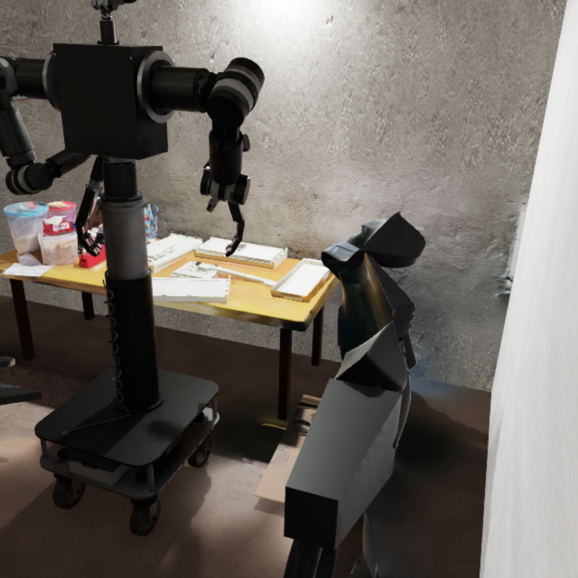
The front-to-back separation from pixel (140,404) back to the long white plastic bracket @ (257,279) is 0.68 meters.
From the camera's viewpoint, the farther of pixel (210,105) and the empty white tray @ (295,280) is the empty white tray @ (295,280).
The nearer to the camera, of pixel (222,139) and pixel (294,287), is pixel (222,139).
